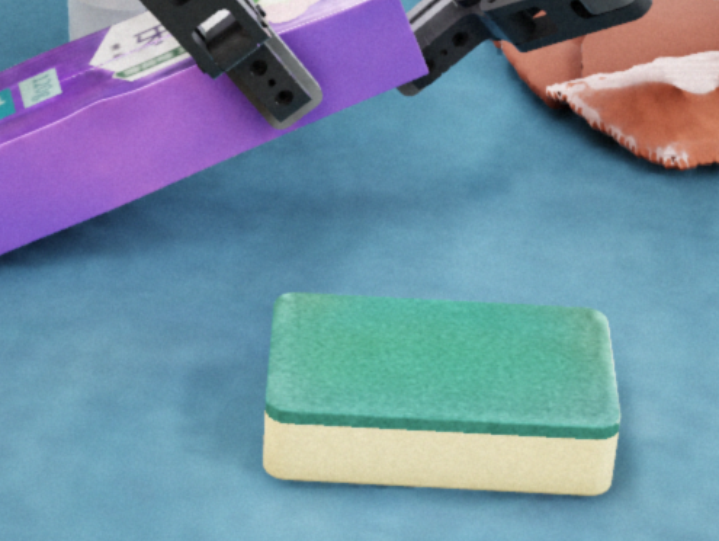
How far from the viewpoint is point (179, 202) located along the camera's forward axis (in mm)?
873

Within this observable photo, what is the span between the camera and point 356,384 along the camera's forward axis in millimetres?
728

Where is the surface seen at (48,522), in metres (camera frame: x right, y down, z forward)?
(-0.096, 0.078, 0.706)

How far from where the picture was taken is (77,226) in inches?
33.66

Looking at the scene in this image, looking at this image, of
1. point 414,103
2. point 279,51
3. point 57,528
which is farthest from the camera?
point 414,103

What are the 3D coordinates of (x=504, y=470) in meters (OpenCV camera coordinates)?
(0.046, 0.063, 0.725)

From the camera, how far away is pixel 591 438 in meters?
0.718

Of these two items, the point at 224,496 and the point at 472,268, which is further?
the point at 472,268

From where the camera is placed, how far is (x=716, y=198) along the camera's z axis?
896 millimetres

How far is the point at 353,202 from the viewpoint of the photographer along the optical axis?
88.0 cm

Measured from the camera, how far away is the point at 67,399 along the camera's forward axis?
761 millimetres

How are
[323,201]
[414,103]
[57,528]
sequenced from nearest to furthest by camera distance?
[57,528] → [323,201] → [414,103]

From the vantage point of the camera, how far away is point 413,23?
85.4cm

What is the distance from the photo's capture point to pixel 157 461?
2.410 feet

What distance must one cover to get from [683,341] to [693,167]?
0.119 metres

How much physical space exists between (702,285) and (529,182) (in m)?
0.092

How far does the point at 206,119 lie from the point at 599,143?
0.190m

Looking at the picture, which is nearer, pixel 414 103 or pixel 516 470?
pixel 516 470

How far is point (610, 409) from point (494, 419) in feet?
0.124

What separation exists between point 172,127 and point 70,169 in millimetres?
39

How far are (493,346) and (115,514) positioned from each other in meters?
0.135

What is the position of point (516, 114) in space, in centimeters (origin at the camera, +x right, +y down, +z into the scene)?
(6.5, -6.4, 94.7)
